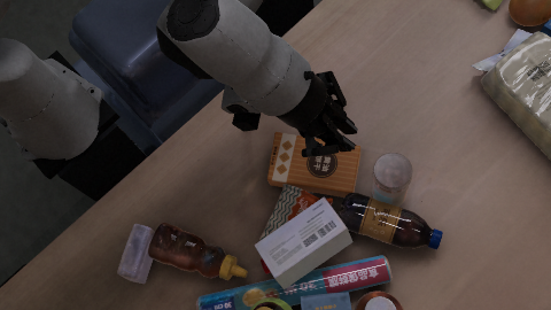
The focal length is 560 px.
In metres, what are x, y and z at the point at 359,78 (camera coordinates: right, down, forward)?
(0.148, -0.134, 1.000)

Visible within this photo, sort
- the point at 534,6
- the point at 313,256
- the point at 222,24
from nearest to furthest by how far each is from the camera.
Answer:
the point at 222,24
the point at 313,256
the point at 534,6

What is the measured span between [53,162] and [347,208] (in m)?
0.53

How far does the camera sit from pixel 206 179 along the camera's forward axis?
0.97 m

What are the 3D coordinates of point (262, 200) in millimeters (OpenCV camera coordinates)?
(-22, 76, 944)

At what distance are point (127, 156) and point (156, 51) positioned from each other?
0.740 feet

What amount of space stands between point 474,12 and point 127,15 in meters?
0.64

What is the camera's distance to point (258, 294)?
33.20 inches

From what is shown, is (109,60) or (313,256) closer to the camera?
(313,256)

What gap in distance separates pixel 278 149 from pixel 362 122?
15.3 cm

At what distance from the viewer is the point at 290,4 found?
1.19 meters

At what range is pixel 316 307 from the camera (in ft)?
2.62

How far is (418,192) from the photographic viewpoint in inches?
35.97

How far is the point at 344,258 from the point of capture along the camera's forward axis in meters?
0.89

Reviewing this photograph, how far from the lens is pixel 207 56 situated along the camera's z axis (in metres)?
0.61

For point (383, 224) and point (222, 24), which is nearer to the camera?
point (222, 24)

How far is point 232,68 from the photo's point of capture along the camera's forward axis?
2.046ft
